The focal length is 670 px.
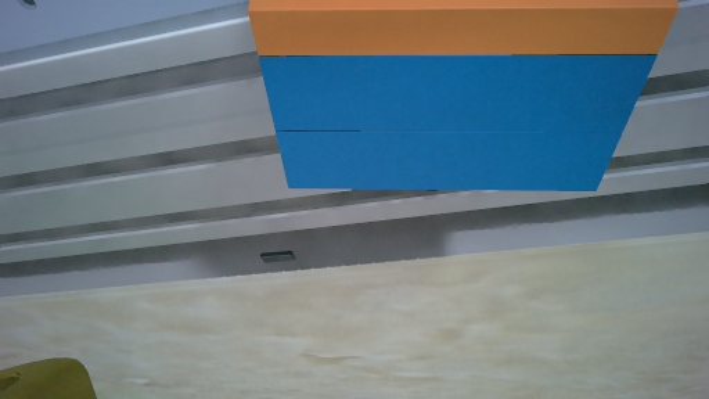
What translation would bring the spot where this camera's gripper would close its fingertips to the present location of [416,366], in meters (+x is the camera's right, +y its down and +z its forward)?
(0.021, 0.048, 0.223)

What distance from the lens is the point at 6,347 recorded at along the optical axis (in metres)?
0.319

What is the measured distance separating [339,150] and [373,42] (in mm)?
29

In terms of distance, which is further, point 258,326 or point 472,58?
point 258,326

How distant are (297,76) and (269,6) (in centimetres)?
1.5

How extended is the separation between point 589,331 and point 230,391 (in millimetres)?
190

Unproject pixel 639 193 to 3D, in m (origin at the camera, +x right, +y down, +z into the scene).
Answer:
(0.094, -0.002, 0.221)

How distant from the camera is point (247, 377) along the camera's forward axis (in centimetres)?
34.0

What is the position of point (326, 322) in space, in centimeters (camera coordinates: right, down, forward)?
(-1.2, 5.1, 27.8)

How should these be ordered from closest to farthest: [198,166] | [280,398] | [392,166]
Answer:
[392,166] → [198,166] → [280,398]

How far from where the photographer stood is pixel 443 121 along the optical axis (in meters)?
0.121

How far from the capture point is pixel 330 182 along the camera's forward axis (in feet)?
0.456

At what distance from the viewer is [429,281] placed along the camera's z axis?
9.58 inches

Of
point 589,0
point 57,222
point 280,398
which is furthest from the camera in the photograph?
point 280,398

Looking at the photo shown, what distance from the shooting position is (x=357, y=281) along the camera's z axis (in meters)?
0.246

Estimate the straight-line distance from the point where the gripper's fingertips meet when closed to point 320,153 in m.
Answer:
0.056

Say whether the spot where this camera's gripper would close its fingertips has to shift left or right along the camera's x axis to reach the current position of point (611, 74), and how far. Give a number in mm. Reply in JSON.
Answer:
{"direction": "right", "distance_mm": 34}

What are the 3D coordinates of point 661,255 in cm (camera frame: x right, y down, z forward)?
(10.0, 1.8, 22.0)

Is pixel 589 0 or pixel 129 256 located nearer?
pixel 589 0

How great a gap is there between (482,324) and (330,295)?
2.55 inches

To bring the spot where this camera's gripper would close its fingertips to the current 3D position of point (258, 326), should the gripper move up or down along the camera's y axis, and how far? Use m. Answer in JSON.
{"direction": "down", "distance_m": 0.023}

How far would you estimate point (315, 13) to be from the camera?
0.102m

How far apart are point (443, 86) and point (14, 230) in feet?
0.590

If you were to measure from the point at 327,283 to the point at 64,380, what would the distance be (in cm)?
16.2

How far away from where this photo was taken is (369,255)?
23.6 centimetres

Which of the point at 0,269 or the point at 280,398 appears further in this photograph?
the point at 280,398

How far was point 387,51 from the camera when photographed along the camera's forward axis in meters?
0.108
